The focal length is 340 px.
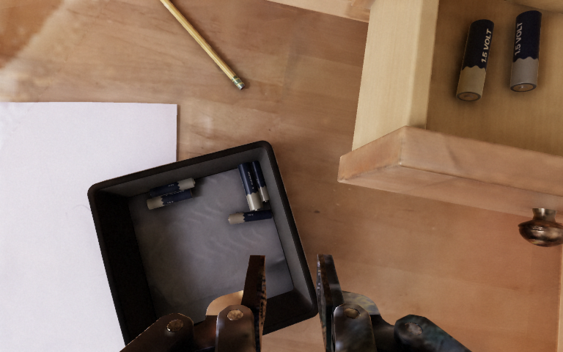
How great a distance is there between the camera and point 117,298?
284 millimetres

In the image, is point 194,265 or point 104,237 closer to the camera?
point 104,237

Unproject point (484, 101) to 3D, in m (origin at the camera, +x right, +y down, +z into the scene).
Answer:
(0.132, -0.048, 0.220)

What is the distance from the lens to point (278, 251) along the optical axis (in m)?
0.355

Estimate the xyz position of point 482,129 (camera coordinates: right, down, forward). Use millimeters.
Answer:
(129, -30, 217)

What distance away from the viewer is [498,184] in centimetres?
13.9

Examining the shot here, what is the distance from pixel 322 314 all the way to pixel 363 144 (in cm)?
10.0

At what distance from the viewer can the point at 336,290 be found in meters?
0.128

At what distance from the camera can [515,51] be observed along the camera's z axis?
21.8cm

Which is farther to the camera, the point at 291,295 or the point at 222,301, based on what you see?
the point at 291,295

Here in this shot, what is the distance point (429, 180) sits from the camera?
0.154 m

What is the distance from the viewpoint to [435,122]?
0.705ft

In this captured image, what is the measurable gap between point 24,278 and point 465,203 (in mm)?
388

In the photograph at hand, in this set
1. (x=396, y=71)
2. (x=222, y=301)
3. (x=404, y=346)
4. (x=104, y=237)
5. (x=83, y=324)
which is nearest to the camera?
(x=404, y=346)

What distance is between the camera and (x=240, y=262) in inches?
13.74

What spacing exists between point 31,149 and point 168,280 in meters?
0.190

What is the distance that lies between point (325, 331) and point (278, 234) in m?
0.232
